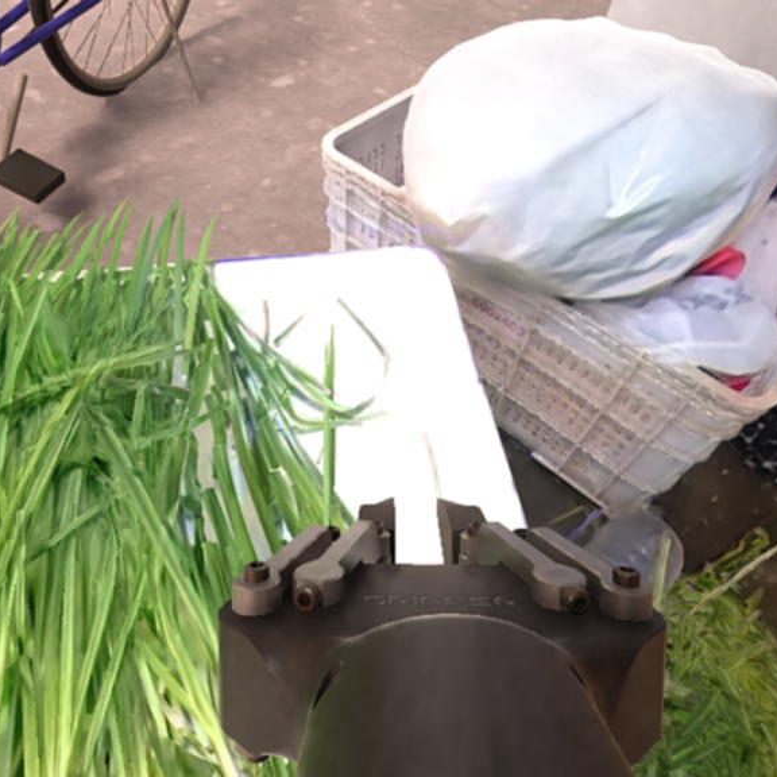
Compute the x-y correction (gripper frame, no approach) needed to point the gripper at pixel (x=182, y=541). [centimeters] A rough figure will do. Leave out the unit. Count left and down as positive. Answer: [+13, +4]
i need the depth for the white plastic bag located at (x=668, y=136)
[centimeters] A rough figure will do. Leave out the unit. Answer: 41
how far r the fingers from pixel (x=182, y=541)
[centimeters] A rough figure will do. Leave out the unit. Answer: 15
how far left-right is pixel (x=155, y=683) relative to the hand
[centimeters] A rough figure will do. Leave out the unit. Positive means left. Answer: +12
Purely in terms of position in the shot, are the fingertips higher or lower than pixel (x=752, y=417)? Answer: lower
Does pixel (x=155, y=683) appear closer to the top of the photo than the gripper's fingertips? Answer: no
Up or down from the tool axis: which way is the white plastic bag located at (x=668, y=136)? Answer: up
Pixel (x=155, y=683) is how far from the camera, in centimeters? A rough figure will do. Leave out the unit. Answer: 26
